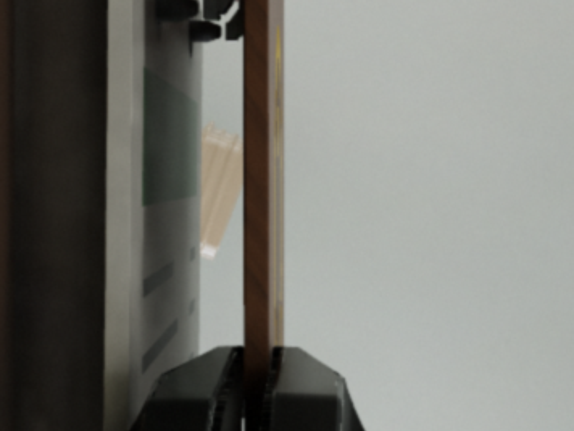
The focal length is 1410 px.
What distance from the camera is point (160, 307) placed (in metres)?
0.207

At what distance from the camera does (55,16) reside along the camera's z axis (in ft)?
0.617

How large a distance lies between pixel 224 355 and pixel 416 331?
57.68 inches

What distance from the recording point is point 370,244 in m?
1.495

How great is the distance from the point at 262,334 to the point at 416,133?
1.149 m

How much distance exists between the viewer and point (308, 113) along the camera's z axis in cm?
132.9

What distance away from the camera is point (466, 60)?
47.25 inches

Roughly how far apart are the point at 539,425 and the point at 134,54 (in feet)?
5.339

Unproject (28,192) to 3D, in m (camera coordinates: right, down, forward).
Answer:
(-0.035, -0.003, 0.190)

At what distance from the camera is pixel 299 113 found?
4.374 feet

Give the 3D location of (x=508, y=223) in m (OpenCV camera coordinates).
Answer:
(0.219, 0.008, 1.389)

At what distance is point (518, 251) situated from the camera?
1.425m

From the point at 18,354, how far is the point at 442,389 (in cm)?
157.0

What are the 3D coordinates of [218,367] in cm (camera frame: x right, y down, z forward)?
(-0.8, 1.8, 16.8)

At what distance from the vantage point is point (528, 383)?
5.434ft

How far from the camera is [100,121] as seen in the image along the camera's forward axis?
0.189m
